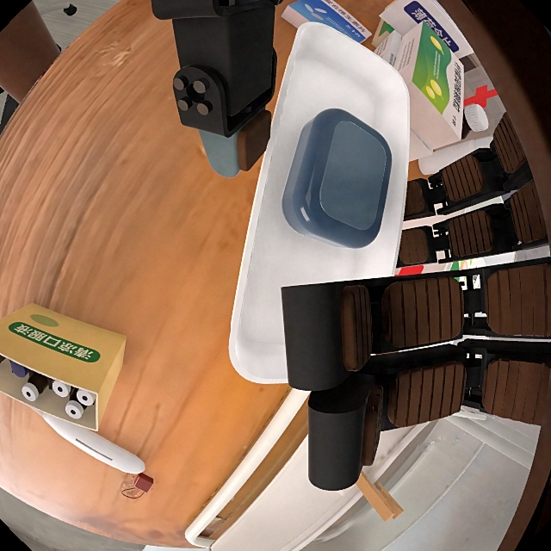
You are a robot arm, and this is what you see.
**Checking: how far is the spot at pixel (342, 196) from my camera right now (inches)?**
3.9 inches.

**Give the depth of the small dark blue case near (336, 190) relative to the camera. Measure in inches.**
3.9 inches.

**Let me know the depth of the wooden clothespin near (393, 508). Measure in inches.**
4.1 inches.

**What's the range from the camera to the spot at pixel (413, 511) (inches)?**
10.0 inches.

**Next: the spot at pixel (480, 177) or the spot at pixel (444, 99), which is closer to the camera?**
The spot at pixel (480, 177).

